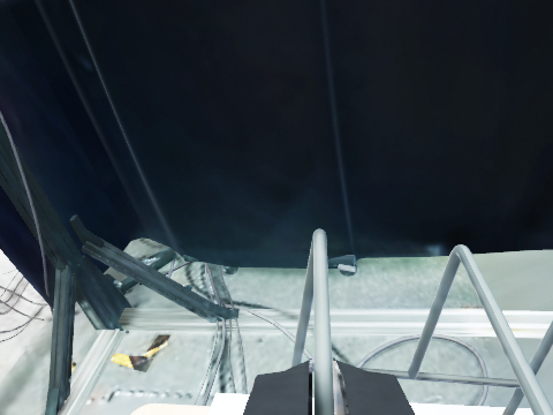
> Is the surface at column 459, row 378 or is the surface at column 456, row 258 the farther one from the camera? Answer in a sentence.
From the camera's viewpoint, the farther of the surface at column 459, row 378 and the surface at column 456, row 258 is the surface at column 459, row 378.
> Is the surface at column 324, row 327 or is the surface at column 400, row 409 the farther one from the camera? Answer in a sentence.
From the camera's viewpoint, the farther of the surface at column 324, row 327 and the surface at column 400, row 409 is the surface at column 324, row 327.
> Is the surface at column 303, row 324 or is the surface at column 490, row 318 the farther one from the camera? Answer in a sentence.
From the camera's viewpoint, the farther of the surface at column 303, row 324 and the surface at column 490, row 318 is the surface at column 303, row 324.
> What's the depth of the surface at column 361, row 371 in this frame? Answer in a sentence.
The camera sees the surface at column 361, row 371 at a depth of 98 mm.
